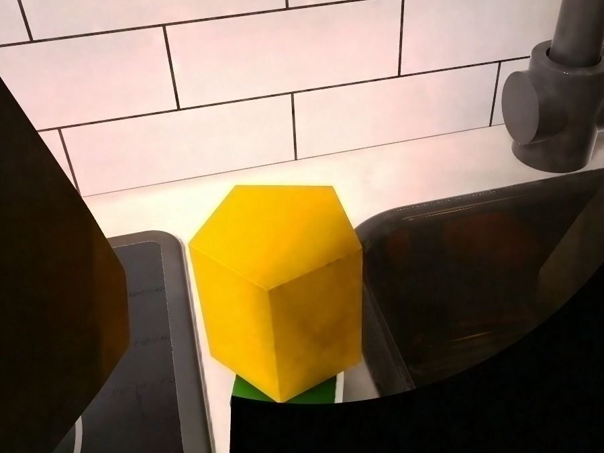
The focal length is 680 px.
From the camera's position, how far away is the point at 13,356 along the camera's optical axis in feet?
0.21

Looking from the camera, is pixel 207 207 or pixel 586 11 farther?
pixel 207 207

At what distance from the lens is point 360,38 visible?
28.6cm

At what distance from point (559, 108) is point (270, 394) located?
0.18 meters

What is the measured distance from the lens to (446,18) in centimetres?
28.9

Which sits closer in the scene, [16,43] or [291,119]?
[16,43]

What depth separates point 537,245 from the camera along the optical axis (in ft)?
0.96

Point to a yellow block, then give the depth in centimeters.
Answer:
(260, 250), 15.2 centimeters

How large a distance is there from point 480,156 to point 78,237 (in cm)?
25.8

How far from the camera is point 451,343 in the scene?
300mm

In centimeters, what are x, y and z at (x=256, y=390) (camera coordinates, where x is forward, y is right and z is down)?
(17.1, -1.2, 4.2)

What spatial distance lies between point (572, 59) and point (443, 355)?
0.445 feet

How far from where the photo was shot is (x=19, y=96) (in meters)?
0.27

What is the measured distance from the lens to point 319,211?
6.38 inches

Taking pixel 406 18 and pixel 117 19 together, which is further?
pixel 406 18

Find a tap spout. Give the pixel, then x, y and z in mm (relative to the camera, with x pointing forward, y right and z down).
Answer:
[577,16], at (262, 107, -82)

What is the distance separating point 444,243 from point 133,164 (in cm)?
13.8

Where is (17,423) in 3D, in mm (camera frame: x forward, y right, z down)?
(66, -28, 19)

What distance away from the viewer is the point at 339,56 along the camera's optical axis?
289 mm
